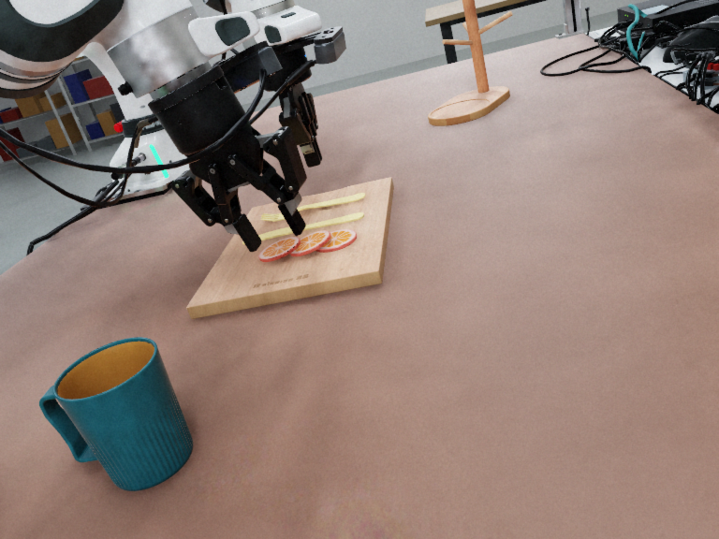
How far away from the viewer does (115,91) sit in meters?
1.301

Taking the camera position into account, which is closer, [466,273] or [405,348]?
[405,348]

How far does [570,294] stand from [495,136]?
57.5 cm

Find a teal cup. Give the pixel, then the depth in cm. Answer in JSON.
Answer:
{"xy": [135, 402], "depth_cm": 46.7}

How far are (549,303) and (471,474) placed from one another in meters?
0.219

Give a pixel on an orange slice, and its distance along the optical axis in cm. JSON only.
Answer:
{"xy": [339, 240], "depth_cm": 79.8}

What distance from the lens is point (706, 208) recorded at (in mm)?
675

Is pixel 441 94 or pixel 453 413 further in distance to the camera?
pixel 441 94

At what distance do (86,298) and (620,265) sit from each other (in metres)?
0.711

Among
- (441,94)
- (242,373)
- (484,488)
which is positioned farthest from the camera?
(441,94)

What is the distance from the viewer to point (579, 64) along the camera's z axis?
1.436 m

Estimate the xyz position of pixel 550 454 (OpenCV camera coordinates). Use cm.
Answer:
(12.8, 12.4, 42.5)

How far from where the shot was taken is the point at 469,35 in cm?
131.6

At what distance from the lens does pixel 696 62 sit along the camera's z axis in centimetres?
104.5

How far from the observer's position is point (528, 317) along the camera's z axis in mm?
576

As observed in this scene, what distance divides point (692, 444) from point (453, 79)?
139.7 centimetres

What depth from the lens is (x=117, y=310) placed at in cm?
84.2

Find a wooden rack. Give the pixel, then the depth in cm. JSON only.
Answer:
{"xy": [465, 112], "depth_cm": 125.1}

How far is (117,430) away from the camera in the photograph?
0.468 meters

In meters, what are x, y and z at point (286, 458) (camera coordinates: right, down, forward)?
(-0.056, 0.146, 0.490)
